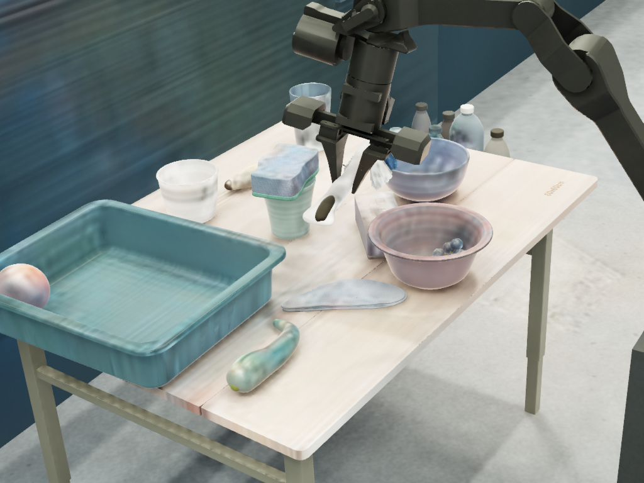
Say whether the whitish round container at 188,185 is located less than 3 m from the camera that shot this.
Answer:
Yep
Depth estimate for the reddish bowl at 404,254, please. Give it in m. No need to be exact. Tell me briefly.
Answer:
Around 1.3 m.
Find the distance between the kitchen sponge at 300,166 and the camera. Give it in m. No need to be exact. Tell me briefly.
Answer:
Roughly 1.5 m.
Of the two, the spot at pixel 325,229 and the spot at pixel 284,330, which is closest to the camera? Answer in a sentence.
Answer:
Pretty sure it's the spot at pixel 284,330.
